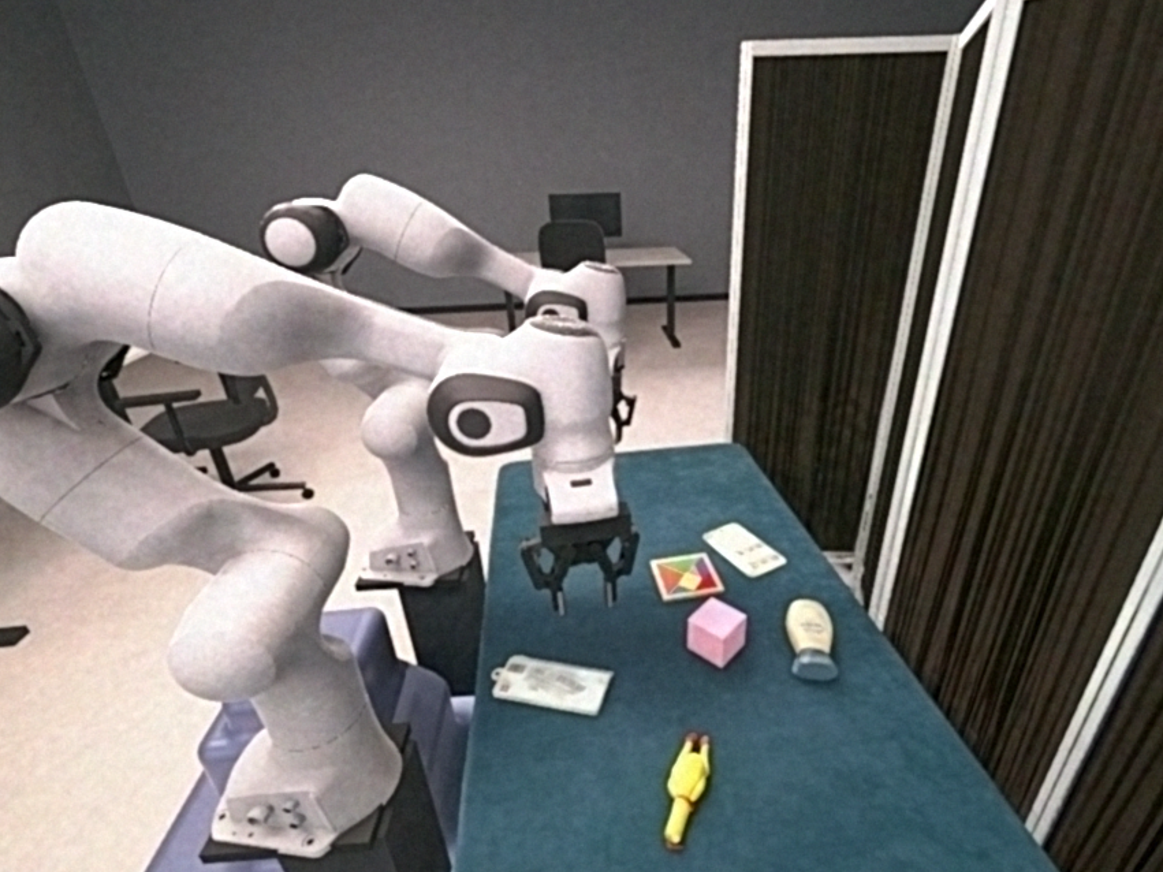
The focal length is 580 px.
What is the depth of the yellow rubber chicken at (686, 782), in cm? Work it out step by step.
True size ≈ 14.4 cm
Edges: (667, 843), (701, 739)
Apparent size = sqrt((701 - 667)^2 + (843 - 739)^2) = 109 px
Depth = focal length * true size / apparent size = 580 * 14.4 / 109 = 76.6 cm
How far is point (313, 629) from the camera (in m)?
0.619
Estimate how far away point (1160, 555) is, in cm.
88.6
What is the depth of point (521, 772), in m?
0.812
